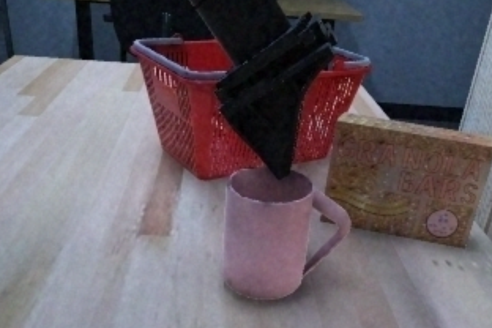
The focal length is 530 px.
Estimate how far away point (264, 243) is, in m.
0.44
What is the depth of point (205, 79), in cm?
58.3
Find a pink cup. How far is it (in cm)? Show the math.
Location: (262, 227)
Edge pixels: (224, 230), (344, 237)
Span in pixels = √((344 − 224)² + (237 − 230)²) = 120 px
True span ≈ 10.6 cm
Depth = focal length × true span / span in pixels = 530 × 10.6 / 120 = 46.8 cm
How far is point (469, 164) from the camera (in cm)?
54.1
